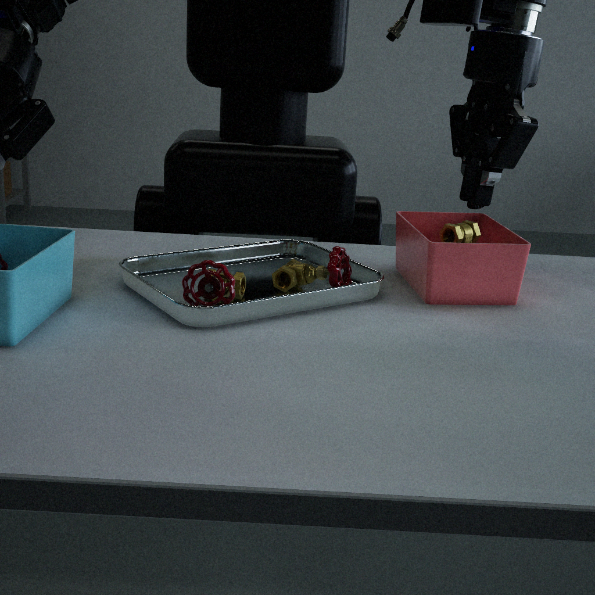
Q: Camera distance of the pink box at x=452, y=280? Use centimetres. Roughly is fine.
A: 81
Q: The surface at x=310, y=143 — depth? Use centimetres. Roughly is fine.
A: 116
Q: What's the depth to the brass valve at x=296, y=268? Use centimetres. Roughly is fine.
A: 82
